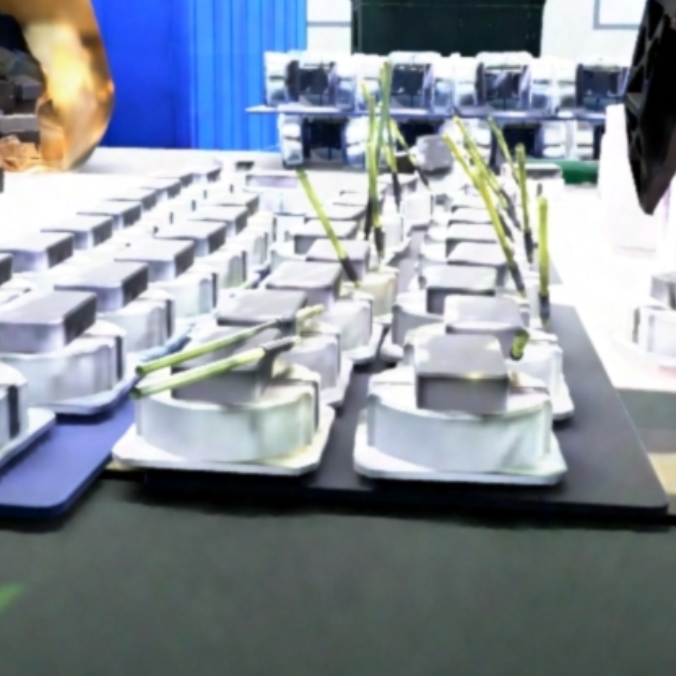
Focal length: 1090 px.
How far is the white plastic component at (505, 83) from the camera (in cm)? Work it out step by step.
True size ≈ 8.4 cm
Edges: (452, 81), (554, 85)
Size in pixels = √((554 - 452)² + (85 - 81)²) = 102 px
Depth = focal length × true size / size in pixels = 1090 × 8.4 / 102 = 89.8 cm
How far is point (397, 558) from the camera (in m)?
0.236
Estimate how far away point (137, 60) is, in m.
1.151
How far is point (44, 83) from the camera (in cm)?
96.6
